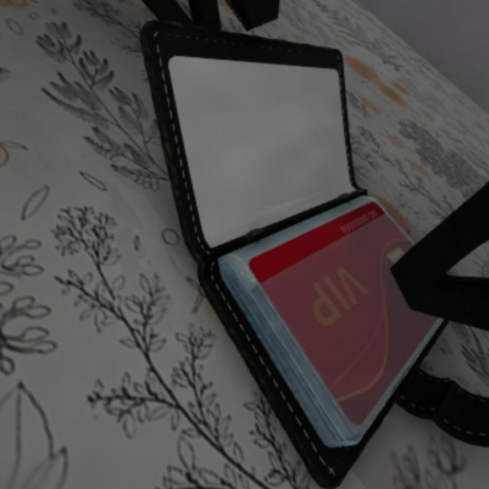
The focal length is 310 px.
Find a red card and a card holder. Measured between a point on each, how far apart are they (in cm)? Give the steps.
Red card: pixel (290, 250), depth ~ 11.0 cm
Card holder: pixel (251, 121), depth ~ 11.8 cm
Difference across the image ~ 5.0 cm
Depth difference = 11.8 - 11.0 = 0.8 cm
Straight-line distance = sqrt(difference across the image**2 + depth difference**2) = sqrt(5.0**2 + 0.8**2) = 5.1 cm
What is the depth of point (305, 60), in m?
0.138
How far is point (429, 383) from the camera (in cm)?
11.6
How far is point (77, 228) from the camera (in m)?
0.098
